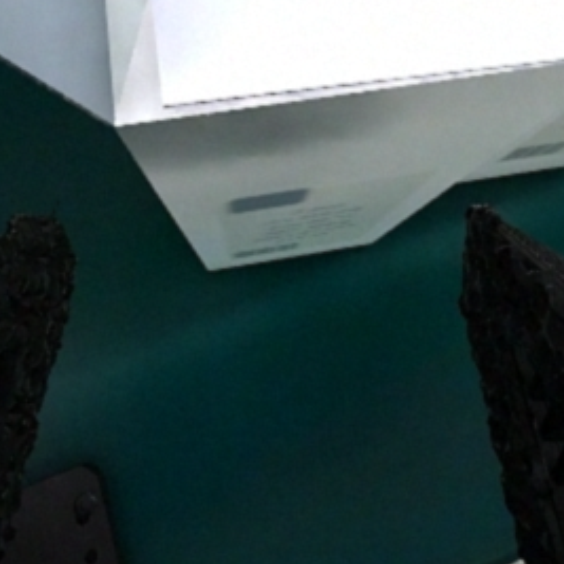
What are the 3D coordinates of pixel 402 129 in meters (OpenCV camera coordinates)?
(0.024, -0.031, 0.109)

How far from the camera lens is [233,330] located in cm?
29.6

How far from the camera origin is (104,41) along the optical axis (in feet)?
0.27

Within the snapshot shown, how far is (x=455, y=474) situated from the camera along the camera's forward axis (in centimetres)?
29.7

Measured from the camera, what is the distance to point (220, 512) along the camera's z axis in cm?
29.1

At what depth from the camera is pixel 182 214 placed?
152 millimetres

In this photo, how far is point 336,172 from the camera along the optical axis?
135 millimetres

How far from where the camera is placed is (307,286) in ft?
0.98

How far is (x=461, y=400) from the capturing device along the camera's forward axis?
29.9 cm

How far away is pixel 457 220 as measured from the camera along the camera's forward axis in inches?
12.03

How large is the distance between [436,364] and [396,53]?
0.23m

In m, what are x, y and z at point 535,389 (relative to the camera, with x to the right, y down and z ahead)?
(0.035, 0.013, 0.086)

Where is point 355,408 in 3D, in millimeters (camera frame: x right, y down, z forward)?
(35, 54, 297)
